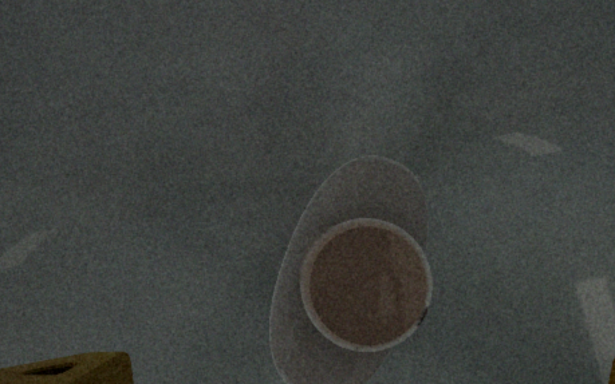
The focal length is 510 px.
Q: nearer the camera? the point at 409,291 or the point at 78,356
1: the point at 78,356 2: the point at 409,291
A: 1
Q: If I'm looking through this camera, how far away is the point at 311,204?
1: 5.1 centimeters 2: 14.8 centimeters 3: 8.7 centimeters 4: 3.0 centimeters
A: 2
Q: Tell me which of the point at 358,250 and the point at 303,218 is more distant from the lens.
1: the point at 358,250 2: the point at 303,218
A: 2
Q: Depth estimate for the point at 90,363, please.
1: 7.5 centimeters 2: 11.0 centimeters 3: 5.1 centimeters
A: 1
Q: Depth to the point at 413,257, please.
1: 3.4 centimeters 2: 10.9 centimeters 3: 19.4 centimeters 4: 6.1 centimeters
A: 2
